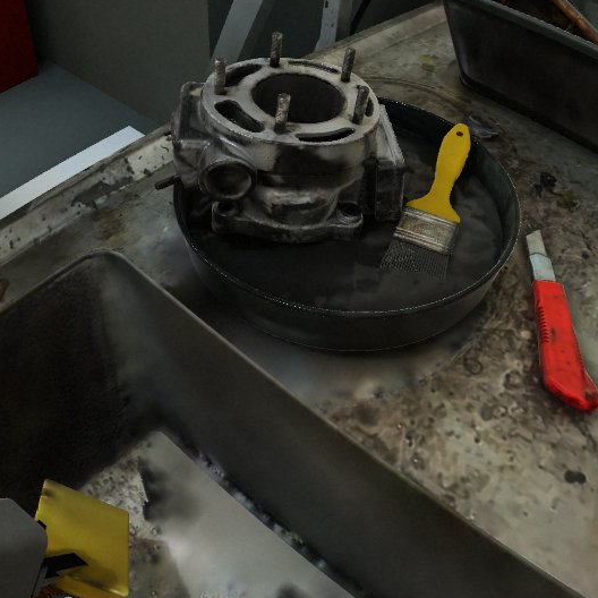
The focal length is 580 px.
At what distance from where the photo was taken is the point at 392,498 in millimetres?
369

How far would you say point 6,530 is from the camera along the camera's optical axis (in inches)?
11.26

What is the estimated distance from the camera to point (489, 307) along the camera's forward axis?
1.420 feet

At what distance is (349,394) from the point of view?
382 mm

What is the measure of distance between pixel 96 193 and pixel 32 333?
0.454ft

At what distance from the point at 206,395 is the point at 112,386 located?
0.139 metres

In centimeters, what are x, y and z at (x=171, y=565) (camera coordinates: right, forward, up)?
(-13.8, 57.4, -28.6)

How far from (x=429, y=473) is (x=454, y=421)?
0.042 metres

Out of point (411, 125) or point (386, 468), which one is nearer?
point (386, 468)

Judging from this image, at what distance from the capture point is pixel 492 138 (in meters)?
0.586

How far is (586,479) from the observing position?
338 mm

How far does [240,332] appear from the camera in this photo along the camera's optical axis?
0.413 meters

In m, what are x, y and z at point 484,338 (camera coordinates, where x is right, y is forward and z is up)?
(0.135, 0.414, -0.030)

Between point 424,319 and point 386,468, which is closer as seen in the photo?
point 386,468

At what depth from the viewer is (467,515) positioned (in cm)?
32.6

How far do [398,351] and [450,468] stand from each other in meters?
0.094

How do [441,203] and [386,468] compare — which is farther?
[441,203]
